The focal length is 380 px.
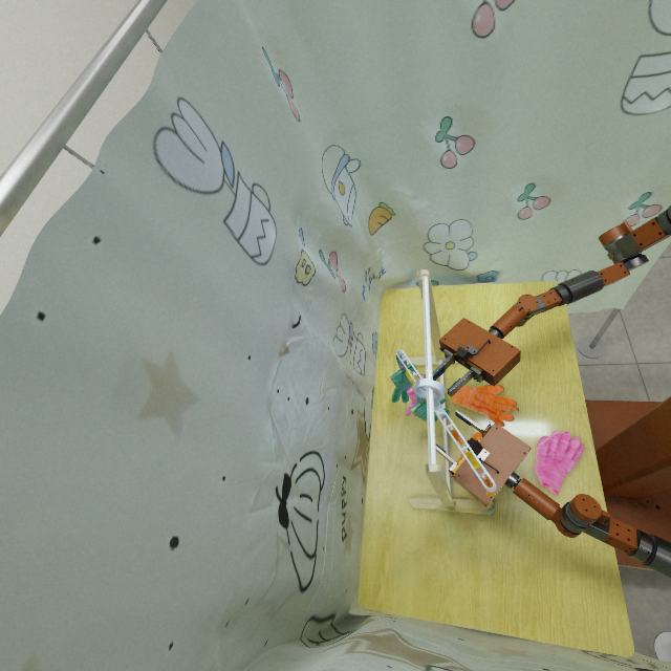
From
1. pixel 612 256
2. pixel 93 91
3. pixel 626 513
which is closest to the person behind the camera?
pixel 93 91

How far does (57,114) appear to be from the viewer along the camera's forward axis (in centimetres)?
31.9

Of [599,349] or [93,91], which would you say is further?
[599,349]

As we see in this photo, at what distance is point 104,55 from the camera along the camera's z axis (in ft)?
1.198

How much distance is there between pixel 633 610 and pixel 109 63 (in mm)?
2058

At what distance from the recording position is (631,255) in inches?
36.61

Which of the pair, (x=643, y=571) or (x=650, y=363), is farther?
(x=650, y=363)

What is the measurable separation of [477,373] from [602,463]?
795 mm

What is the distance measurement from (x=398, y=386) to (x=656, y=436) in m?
0.630

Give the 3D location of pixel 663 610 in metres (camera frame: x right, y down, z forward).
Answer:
(1.163, 0.977, 1.339)

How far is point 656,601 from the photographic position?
1355 millimetres

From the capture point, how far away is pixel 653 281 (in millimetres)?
1923

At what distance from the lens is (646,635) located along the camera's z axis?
4.330 ft

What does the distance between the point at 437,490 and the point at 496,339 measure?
35.8 centimetres

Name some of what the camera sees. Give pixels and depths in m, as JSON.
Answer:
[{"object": "clothes rack", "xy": [453, 505], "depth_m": 1.000}, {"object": "orange glove", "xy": [476, 397], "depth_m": 1.125}, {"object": "white plastic hanger", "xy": [420, 382], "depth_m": 0.734}, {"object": "pink glove", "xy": [548, 467], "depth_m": 0.990}]

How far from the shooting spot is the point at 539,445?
1.025 metres

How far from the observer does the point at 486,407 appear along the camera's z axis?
110.4 centimetres

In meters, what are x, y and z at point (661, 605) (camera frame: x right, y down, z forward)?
(1.162, 0.964, 1.347)
